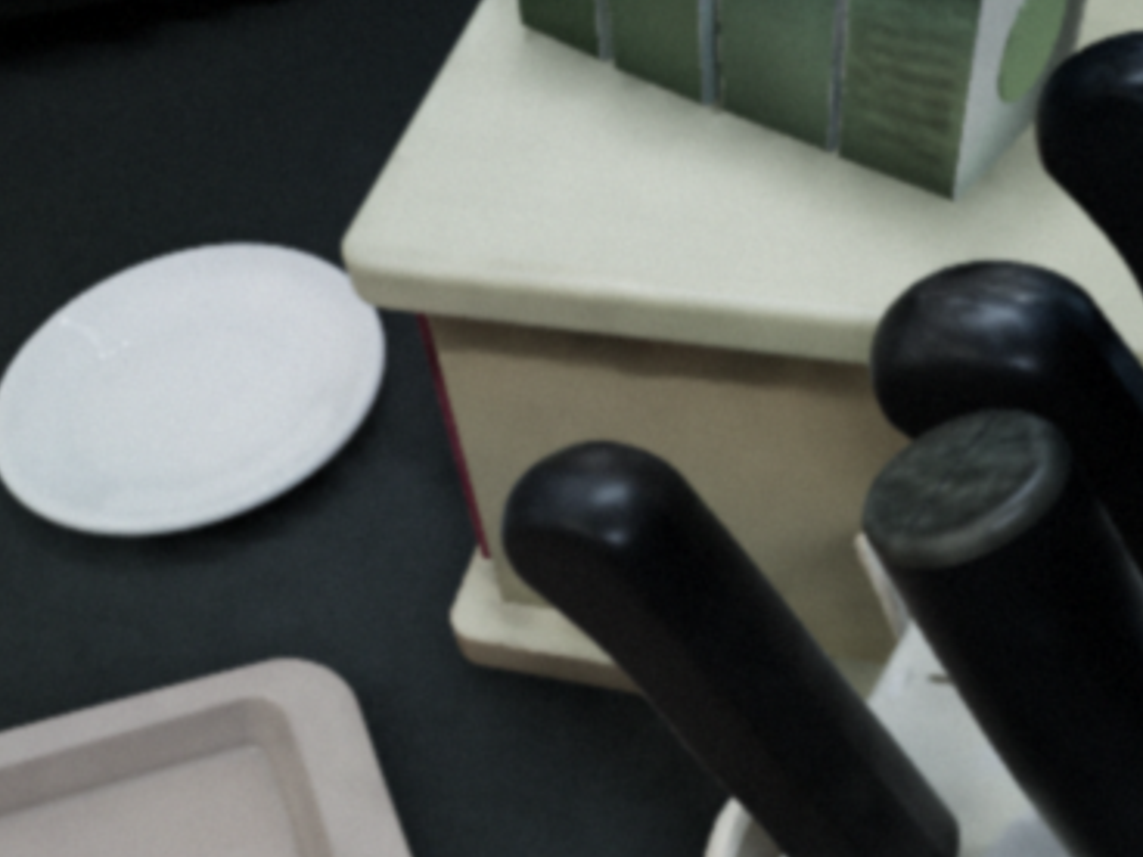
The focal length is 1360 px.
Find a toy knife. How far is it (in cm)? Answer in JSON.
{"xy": [728, 631], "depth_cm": 11.7}
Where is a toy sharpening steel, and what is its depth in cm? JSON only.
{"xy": [1070, 607], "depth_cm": 8.7}
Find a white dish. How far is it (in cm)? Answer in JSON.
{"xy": [256, 361], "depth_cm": 35.4}
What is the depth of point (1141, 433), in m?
0.103
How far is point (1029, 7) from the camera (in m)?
0.188
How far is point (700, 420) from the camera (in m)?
0.227
